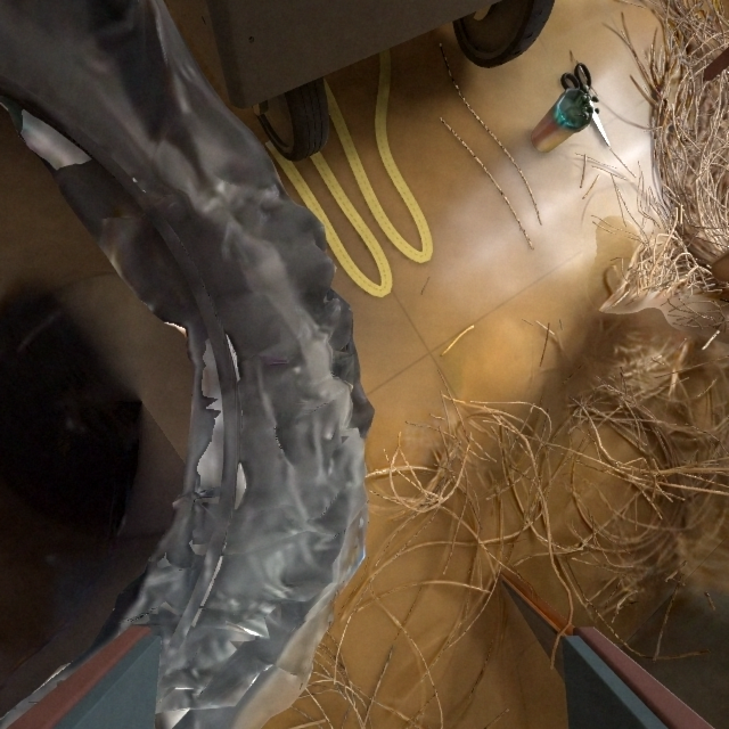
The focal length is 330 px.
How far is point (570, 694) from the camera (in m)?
0.061
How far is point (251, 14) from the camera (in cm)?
22.1
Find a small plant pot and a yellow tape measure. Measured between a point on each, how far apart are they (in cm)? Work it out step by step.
Small plant pot: at (573, 119), depth ~ 53.6 cm
Yellow tape measure: at (336, 120), depth ~ 51.4 cm
Gap across the image ~ 38.4 cm
Depth gap = 53.6 - 51.4 = 2.2 cm
Distance = sqrt(gap across the image**2 + depth gap**2) = sqrt(38.4**2 + 2.2**2) = 38.5 cm
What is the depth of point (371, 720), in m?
0.487
